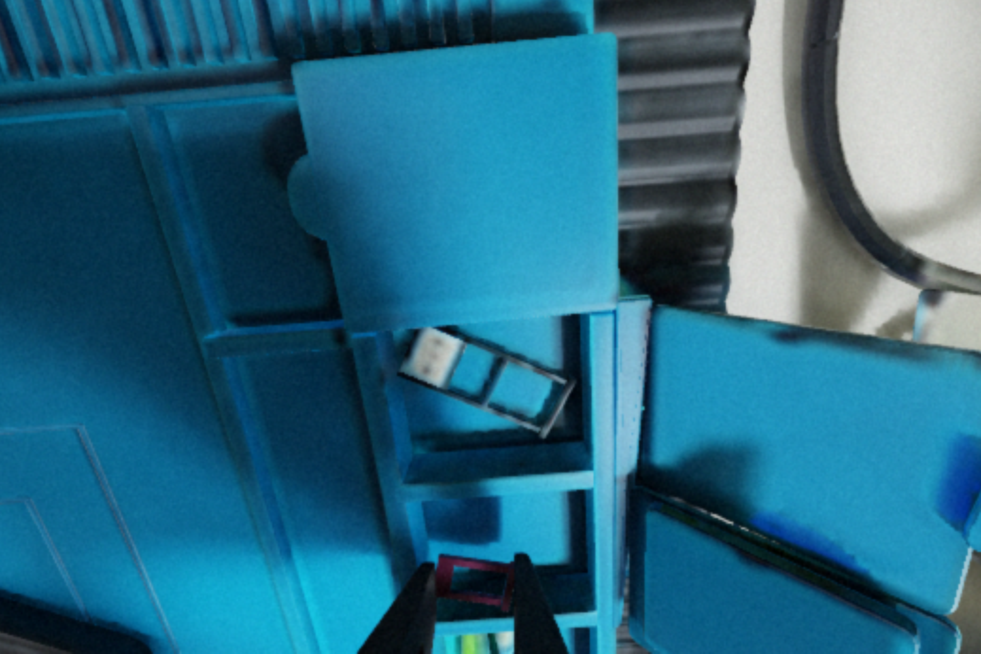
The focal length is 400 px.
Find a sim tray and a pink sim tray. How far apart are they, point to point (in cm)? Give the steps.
Sim tray: at (448, 344), depth ~ 9.0 cm
Pink sim tray: at (443, 579), depth ~ 9.5 cm
Offset in the image plane ~ 5.6 cm
Depth offset = 9.5 - 9.0 = 0.5 cm
Total distance = sqrt(offset in the image plane**2 + depth offset**2) = sqrt(5.6**2 + 0.5**2) = 5.6 cm
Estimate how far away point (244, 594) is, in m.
0.11
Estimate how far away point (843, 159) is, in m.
0.08
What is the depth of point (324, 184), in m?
0.07
